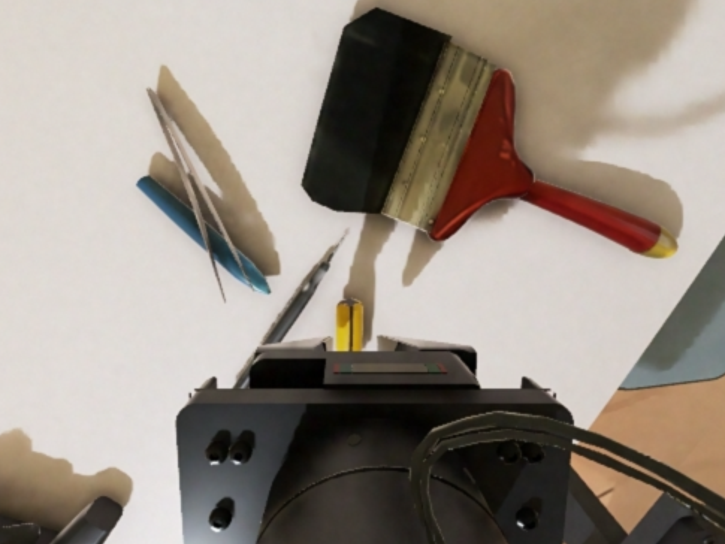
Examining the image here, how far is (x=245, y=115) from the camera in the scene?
0.16 meters

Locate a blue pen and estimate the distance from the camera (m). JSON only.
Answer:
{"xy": [151, 187], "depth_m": 0.153}

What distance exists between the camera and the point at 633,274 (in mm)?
209

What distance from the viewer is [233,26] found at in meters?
0.14

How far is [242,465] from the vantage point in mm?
77

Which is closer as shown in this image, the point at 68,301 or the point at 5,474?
the point at 68,301

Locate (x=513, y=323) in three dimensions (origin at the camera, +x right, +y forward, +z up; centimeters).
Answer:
(10.3, 21.3, -3.3)

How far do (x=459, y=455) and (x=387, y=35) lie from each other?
0.18m

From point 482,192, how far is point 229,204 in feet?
0.50

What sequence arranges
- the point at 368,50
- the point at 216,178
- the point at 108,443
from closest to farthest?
1. the point at 368,50
2. the point at 216,178
3. the point at 108,443

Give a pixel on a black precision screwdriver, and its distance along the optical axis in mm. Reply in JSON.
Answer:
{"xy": [299, 307], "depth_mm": 184}

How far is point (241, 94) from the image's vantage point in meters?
0.15

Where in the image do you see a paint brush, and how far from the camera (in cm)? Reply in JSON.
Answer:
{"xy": [402, 76], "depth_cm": 14.9}

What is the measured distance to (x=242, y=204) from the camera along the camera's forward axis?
6.72 inches

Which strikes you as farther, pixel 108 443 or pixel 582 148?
pixel 108 443

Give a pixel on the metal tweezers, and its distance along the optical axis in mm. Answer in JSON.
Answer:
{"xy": [162, 118], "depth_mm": 146}

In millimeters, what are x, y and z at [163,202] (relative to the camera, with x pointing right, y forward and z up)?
(-117, 155, 42)

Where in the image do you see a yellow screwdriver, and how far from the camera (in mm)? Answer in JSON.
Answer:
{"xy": [346, 334], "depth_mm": 185}

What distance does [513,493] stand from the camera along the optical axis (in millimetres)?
84

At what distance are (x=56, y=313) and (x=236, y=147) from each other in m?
0.17

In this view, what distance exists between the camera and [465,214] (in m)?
0.17

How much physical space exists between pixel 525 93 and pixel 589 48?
0.133 feet
